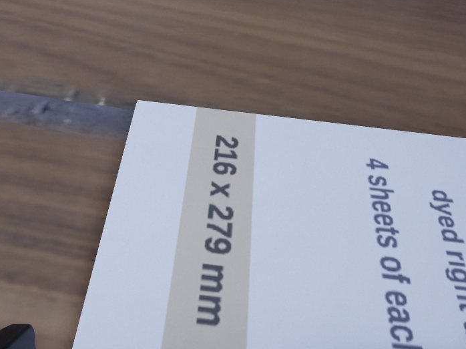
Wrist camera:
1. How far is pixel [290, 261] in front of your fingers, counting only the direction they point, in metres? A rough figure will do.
About 0.05 metres.
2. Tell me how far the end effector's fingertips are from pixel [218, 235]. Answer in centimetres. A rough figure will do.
Distance is 6 centimetres.
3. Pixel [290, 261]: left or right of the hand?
Right, as far as I can tell.
